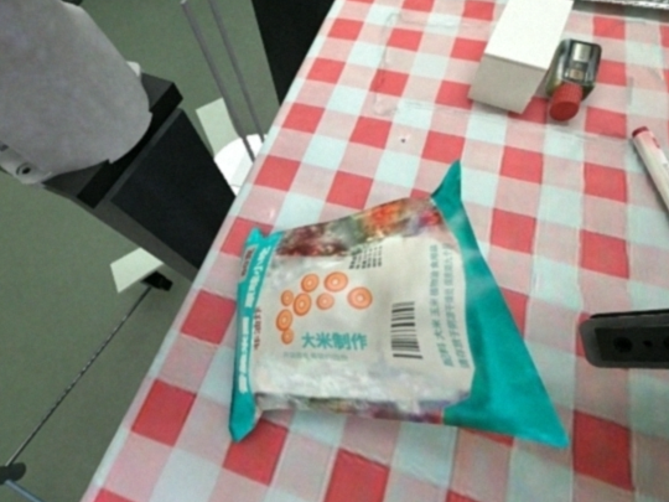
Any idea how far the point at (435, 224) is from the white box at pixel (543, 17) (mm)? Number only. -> 302
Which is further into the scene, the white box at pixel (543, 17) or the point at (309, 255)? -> white box at pixel (543, 17)
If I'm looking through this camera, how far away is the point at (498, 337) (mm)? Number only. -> 177
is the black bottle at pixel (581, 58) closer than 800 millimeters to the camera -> Yes.
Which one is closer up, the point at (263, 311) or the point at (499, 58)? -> point at (263, 311)
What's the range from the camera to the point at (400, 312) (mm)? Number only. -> 199
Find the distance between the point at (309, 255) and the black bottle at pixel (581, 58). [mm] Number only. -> 375
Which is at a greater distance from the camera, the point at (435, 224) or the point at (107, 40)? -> point at (107, 40)
